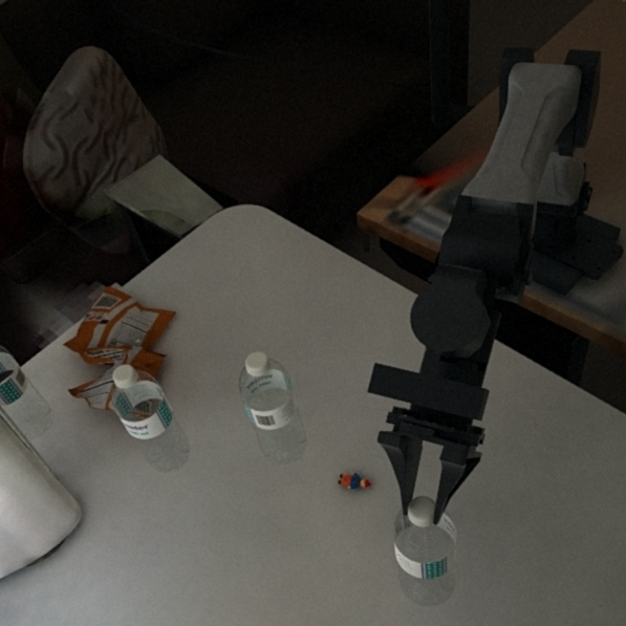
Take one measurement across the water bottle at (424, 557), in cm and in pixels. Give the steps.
Real size ≈ 6.0 cm
Endpoints: (396, 557), (455, 557)
Apparent size = 455 − 396 = 59 px
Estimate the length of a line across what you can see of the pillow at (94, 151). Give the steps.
Real size ≈ 37.2 cm
Endpoints: (70, 230), (121, 70)
Apparent size = √((121 − 70)² + (230 − 70)²) = 168 px
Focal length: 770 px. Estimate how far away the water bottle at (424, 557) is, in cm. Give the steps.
Distance = focal length × real size ÷ apparent size = 770 × 6.0 ÷ 59 = 78.3 cm
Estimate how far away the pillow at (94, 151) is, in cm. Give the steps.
Distance = focal length × real size ÷ apparent size = 770 × 37.2 ÷ 168 = 170.5 cm
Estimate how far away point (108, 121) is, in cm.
165.5
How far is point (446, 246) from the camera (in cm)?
67.6
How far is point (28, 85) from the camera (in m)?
2.136
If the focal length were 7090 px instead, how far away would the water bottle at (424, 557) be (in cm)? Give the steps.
Distance = focal length × real size ÷ apparent size = 7090 × 6.0 ÷ 59 = 721.0 cm
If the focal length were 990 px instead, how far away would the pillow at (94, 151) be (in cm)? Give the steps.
Distance = focal length × real size ÷ apparent size = 990 × 37.2 ÷ 168 = 219.2 cm
